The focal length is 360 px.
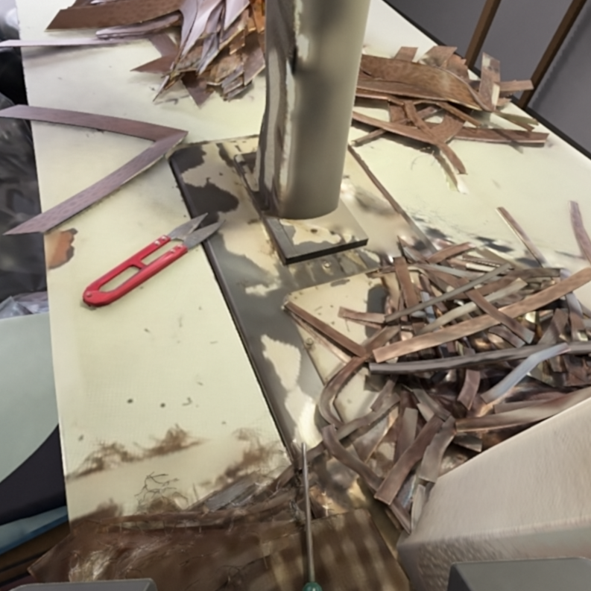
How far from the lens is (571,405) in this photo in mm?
184

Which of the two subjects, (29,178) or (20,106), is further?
(29,178)

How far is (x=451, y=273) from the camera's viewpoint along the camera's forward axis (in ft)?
0.993

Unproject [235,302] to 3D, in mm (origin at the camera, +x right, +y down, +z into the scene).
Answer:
(-44, 10, 273)

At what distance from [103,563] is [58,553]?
0.025 m

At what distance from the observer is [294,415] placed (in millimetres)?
216

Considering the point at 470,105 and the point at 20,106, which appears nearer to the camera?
the point at 20,106

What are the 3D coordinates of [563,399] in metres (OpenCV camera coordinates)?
(0.147, 0.059, 0.189)

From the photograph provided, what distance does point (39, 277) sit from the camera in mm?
1027

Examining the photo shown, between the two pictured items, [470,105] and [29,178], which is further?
[29,178]

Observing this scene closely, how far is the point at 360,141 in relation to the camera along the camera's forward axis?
41.8 centimetres

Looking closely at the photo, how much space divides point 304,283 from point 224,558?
0.196 metres

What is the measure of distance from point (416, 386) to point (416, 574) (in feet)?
0.352

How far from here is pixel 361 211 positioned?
1.165 feet

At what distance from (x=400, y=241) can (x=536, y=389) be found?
0.525ft

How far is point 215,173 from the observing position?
0.375 meters

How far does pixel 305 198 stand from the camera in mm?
313

